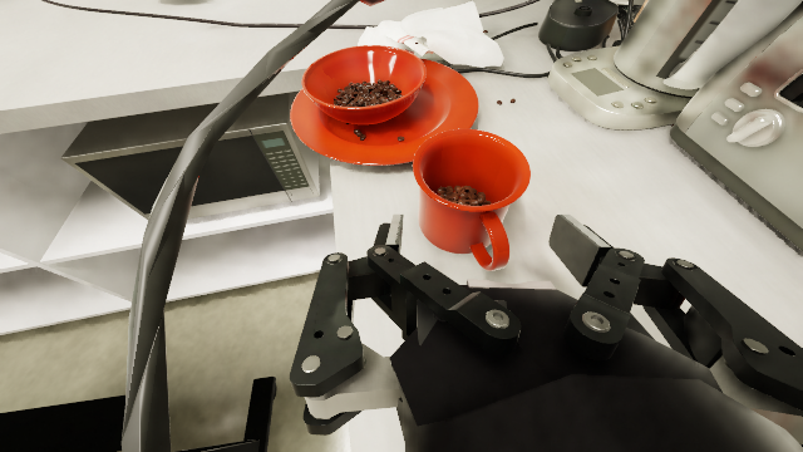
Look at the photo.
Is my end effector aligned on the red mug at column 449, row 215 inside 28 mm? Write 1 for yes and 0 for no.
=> 1
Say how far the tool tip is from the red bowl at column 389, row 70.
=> 317 mm
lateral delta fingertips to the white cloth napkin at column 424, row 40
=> left: 26 mm
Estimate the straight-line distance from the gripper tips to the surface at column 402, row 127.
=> 233 mm
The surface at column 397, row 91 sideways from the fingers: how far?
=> left: 64 mm
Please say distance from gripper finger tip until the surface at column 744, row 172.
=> 308 mm
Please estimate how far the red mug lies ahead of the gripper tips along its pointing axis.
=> 33 mm
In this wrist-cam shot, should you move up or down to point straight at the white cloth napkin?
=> up
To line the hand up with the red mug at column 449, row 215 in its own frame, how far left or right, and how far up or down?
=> left: 9 mm, down: 15 mm
